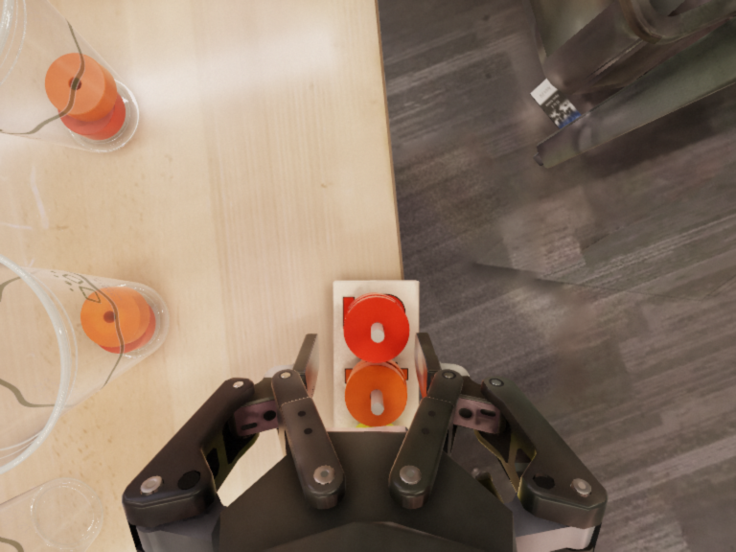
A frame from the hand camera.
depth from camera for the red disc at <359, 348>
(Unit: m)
0.201 m
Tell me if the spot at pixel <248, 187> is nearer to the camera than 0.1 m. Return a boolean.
false
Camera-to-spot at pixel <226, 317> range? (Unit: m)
0.245 m
